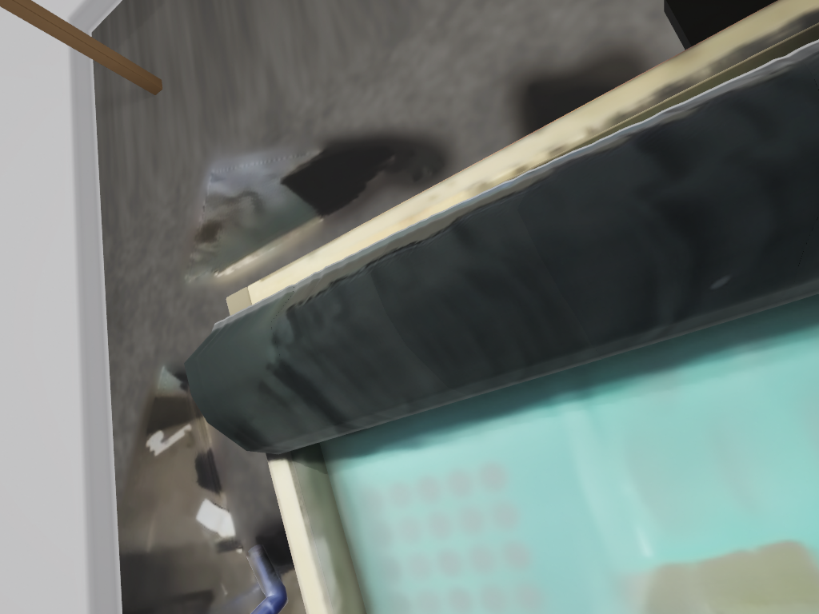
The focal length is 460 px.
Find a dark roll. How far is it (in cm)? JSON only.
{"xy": [261, 406], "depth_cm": 33.0}
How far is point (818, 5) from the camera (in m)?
0.227
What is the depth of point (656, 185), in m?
0.201
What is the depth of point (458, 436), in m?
0.356
